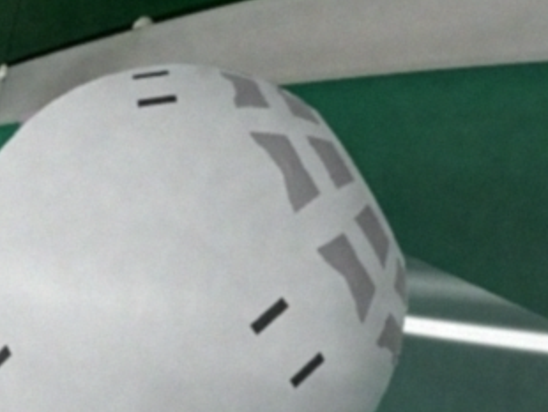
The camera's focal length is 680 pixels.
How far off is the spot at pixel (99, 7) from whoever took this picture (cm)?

Looks like 39 centimetres.

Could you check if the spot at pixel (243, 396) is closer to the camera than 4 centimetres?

Nope

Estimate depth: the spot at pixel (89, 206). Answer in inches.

The depth is 3 inches.

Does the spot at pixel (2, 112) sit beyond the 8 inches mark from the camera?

Yep

